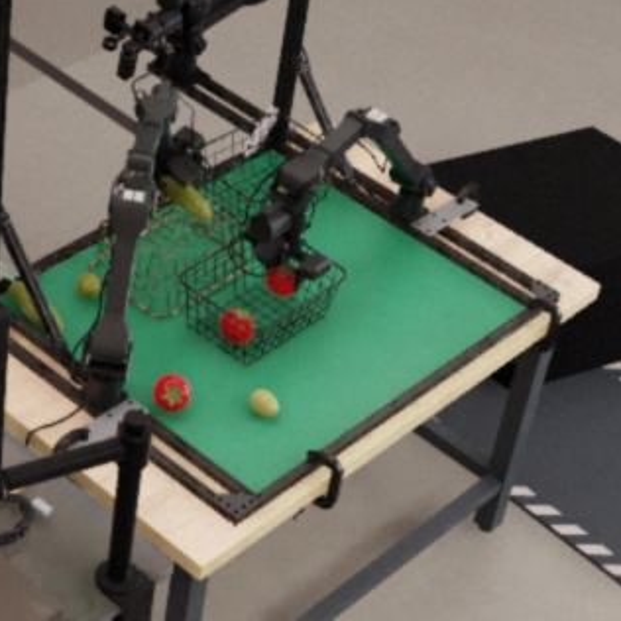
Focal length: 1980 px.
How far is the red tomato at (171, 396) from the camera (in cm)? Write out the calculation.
True span ≈ 7.3 cm
Endpoints: (171, 373), (171, 412)
Span in the image = 412 − 373 = 39 px
Depth = focal length × true span ÷ span in the image = 1980 × 7.3 ÷ 39 = 370.6 cm
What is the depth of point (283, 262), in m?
3.836
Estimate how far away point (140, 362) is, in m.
3.831
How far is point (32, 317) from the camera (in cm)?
386.3
